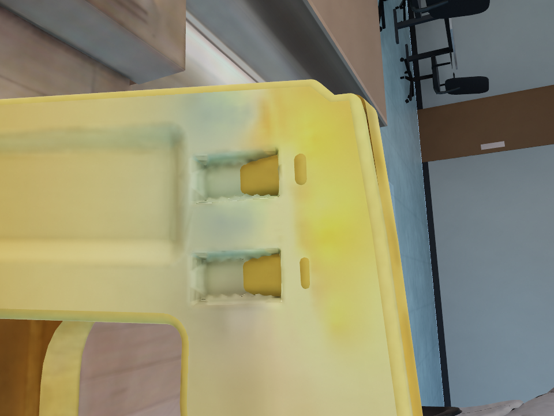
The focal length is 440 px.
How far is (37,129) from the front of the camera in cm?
8.4

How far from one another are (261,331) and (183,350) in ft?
0.043

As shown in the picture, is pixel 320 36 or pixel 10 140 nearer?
pixel 10 140

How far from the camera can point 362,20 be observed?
180.0cm

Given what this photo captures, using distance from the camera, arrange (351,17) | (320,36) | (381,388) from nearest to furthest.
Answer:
(381,388)
(320,36)
(351,17)

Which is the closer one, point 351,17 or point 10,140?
point 10,140

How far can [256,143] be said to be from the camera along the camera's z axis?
2.84 inches

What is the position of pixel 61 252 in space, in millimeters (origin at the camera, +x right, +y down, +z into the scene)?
(-38, 8, 79)

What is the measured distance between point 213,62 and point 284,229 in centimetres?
161.1

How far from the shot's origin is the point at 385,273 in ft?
0.210

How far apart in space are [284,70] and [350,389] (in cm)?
155.4

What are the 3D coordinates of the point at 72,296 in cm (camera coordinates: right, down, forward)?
(-3.4, 1.5, 7.6)

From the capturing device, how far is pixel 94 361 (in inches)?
38.98

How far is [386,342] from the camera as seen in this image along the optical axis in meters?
0.062

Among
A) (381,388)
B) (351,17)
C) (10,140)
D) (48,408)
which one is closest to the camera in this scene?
(381,388)

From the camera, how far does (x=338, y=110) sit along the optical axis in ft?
0.228

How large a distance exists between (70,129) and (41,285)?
0.092 ft

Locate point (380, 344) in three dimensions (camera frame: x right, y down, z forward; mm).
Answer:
(15, 19, 62)

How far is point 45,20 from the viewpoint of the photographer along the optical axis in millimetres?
733

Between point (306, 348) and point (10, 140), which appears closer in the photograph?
point (306, 348)

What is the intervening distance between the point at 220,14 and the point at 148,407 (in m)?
1.045

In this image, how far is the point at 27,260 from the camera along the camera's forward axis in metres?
0.080

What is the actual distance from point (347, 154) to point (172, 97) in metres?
0.032
